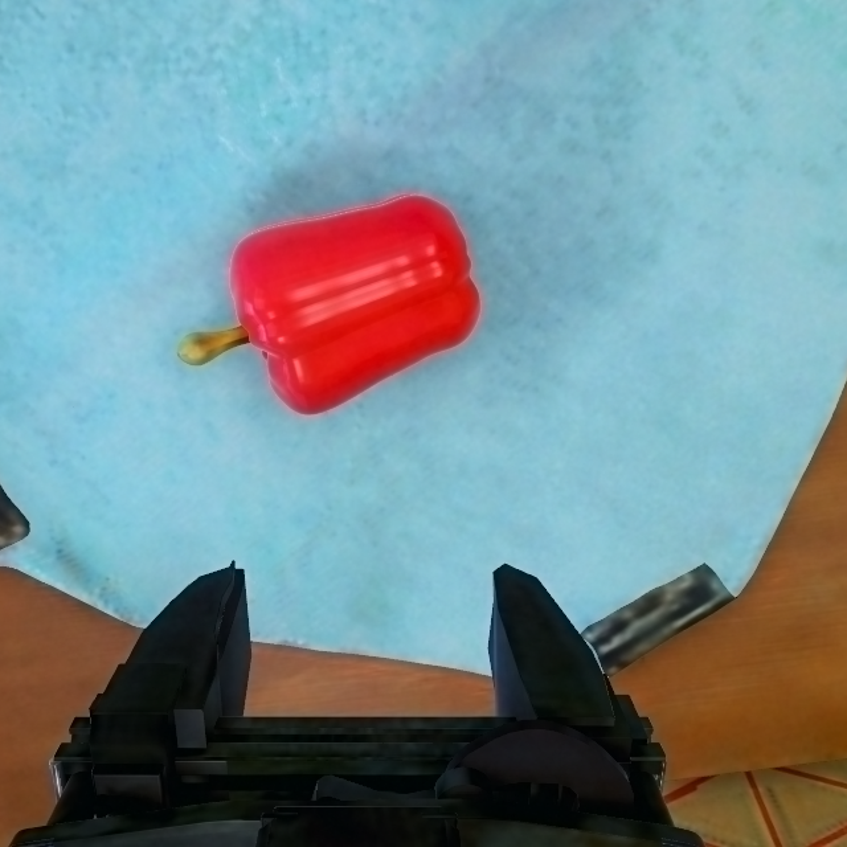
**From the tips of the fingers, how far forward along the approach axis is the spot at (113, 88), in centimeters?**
7.2

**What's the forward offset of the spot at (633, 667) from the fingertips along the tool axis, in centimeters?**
7.9

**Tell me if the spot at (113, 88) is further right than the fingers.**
no

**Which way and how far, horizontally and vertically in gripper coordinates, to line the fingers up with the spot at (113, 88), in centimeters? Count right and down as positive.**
[-6.7, -11.1]

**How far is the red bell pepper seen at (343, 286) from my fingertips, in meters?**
0.073

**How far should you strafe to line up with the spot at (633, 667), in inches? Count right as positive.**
+3.5

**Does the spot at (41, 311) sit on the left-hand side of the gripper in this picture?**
yes

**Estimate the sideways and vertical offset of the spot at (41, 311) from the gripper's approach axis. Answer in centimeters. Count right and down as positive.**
[-9.3, -5.3]

